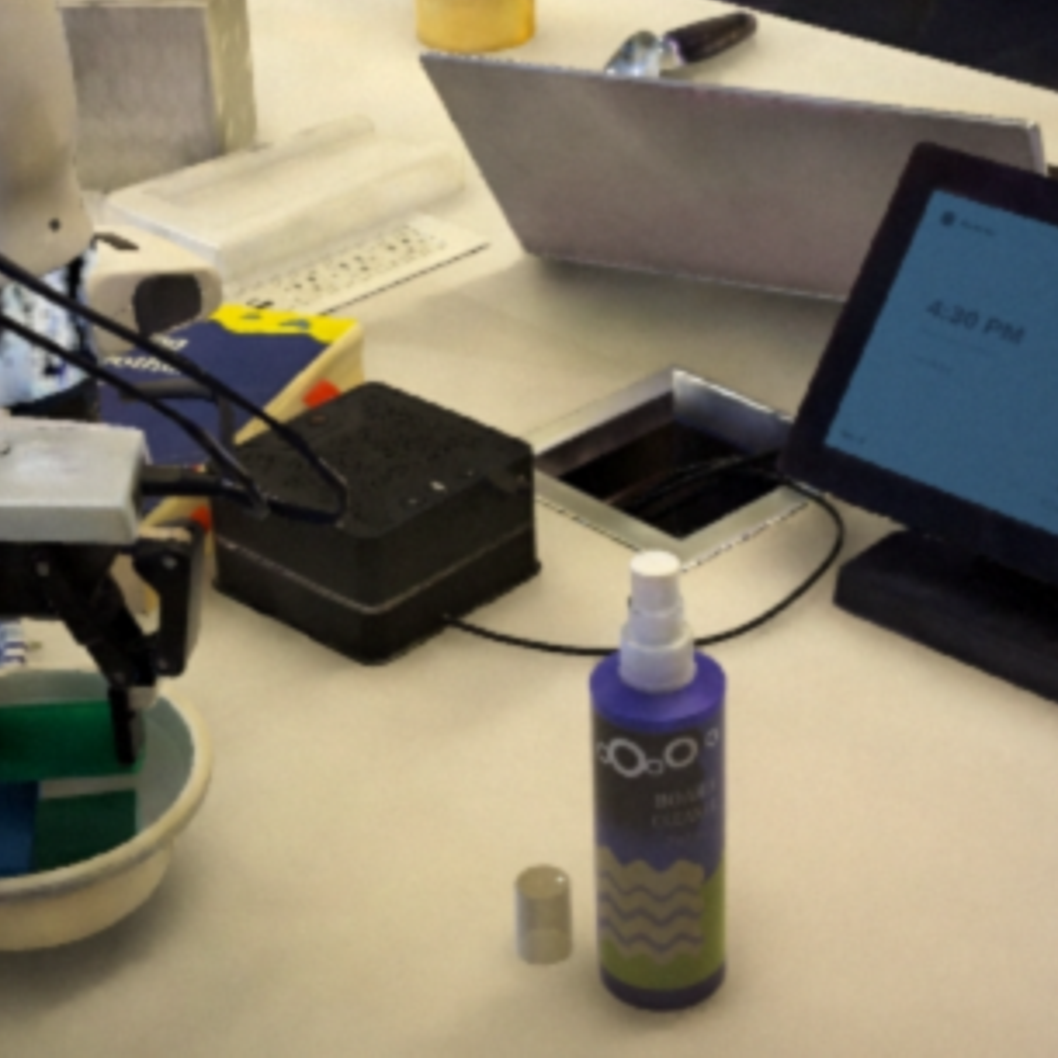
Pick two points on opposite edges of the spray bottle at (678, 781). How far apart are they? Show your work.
Real size ~ 5.0 cm
Opposite edges: (593, 784), (728, 780)
Size in pixels = sqrt((728 - 593)**2 + (784 - 780)**2) = 135 px
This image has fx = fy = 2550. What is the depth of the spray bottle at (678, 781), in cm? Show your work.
Distance = focal length * real size / size in pixels = 2550 * 5.0 / 135 = 94.4 cm
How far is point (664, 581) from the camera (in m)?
0.906
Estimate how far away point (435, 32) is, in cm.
194.8
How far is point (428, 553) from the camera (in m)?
1.197
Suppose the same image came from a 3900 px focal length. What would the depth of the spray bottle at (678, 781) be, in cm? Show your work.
Distance = focal length * real size / size in pixels = 3900 * 5.0 / 135 = 144.4 cm
